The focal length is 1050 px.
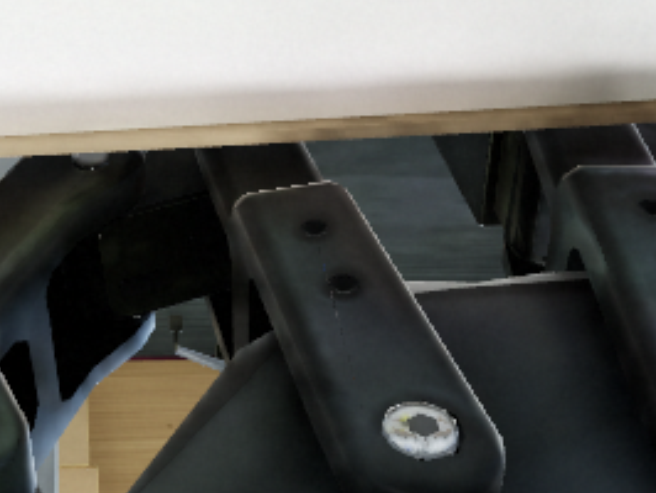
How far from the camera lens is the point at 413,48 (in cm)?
10.7

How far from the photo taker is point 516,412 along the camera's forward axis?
92 millimetres

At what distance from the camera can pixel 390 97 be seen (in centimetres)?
11.5

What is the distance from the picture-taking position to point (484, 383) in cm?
9.5

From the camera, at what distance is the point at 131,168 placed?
0.118 meters

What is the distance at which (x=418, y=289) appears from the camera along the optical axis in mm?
107

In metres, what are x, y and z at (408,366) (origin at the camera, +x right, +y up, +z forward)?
(0.006, -0.009, 0.087)

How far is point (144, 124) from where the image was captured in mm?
113

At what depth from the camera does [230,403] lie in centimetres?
9.2

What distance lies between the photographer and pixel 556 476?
0.286ft

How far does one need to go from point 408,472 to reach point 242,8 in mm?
45

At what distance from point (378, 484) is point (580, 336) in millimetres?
32

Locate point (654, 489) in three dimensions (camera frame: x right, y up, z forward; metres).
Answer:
(0.025, -0.018, 0.086)

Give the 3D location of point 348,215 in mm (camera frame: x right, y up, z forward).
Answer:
(2, 3, 104)
